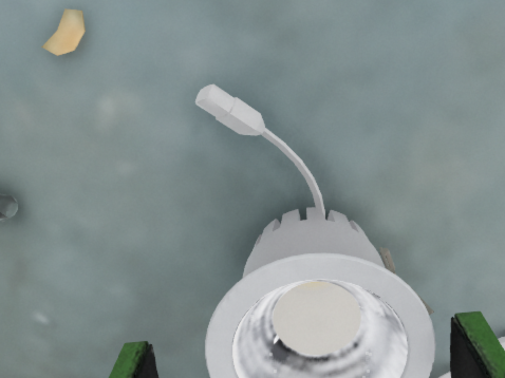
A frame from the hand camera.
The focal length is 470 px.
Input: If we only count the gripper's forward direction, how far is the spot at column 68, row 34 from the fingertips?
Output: Roughly 1.3 inches ahead of the tips.
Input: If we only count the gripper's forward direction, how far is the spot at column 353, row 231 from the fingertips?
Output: Roughly 0.6 inches ahead of the tips.
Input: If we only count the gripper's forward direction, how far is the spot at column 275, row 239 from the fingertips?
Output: Roughly 0.5 inches ahead of the tips.
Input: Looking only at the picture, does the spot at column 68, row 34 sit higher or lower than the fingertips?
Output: The spot at column 68, row 34 is higher in the picture.
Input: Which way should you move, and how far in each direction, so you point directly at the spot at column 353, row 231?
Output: I'd say 0.7 inches to the right and 1.1 inches up.
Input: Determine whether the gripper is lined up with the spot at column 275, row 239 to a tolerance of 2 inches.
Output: Yes
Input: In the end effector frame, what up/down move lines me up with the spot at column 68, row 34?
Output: I'd say 3.5 inches up.
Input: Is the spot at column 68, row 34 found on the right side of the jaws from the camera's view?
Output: No
